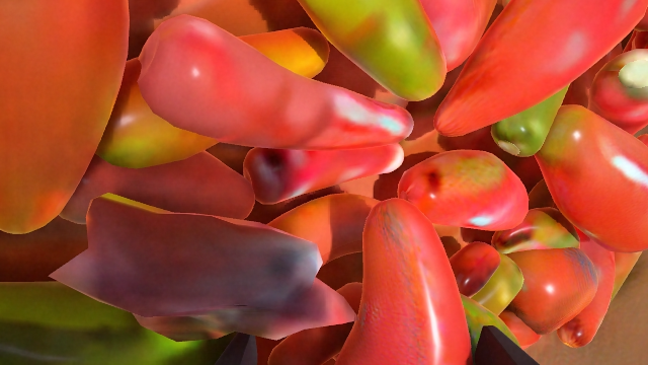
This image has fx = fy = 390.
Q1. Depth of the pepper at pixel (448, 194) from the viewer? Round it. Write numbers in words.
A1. Six inches

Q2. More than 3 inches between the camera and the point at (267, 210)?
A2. Yep

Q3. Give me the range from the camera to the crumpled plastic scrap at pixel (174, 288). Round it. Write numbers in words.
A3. Three inches

